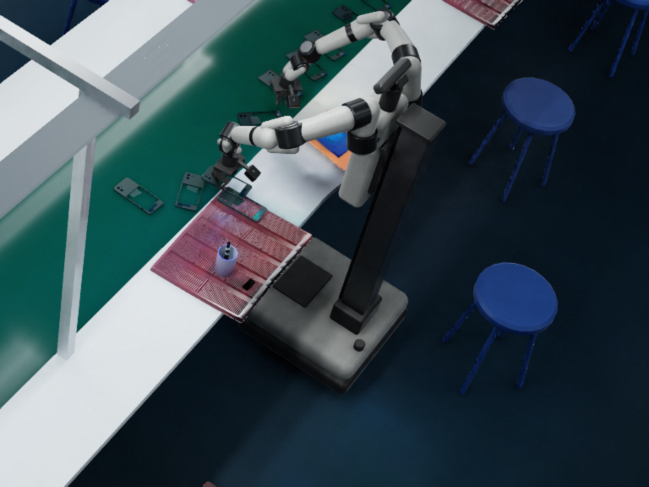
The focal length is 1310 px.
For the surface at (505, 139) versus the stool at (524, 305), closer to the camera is the stool at (524, 305).
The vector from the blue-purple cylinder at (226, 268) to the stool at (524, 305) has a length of 1.2 m.
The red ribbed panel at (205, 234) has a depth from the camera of 4.3 m.
